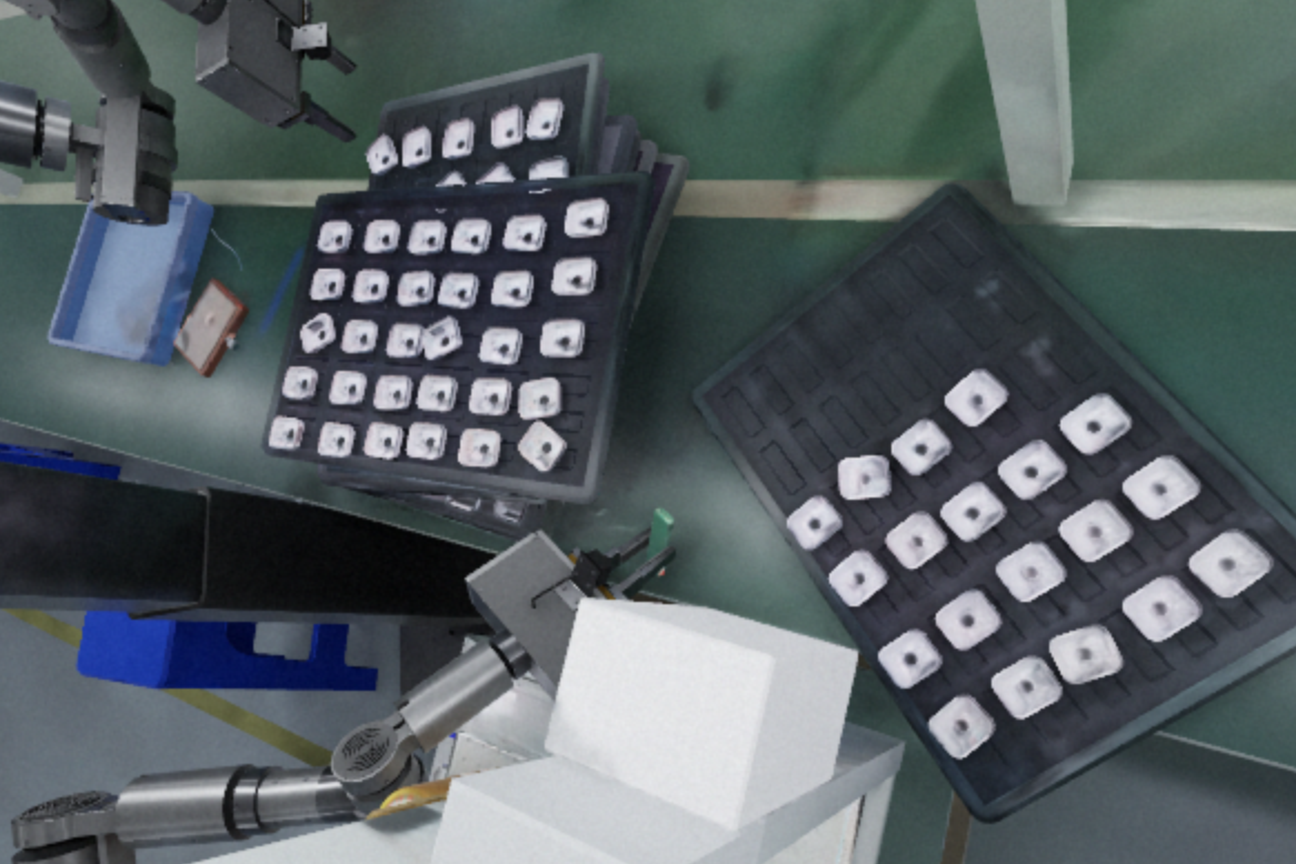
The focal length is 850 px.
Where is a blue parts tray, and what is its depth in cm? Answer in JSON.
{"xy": [125, 276], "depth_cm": 137.3}
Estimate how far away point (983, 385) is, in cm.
70.7
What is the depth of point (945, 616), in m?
0.686
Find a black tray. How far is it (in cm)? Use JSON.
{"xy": [856, 380], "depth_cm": 76.3}
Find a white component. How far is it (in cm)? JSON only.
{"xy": [1230, 554], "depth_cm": 60.6}
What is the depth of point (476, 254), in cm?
88.0
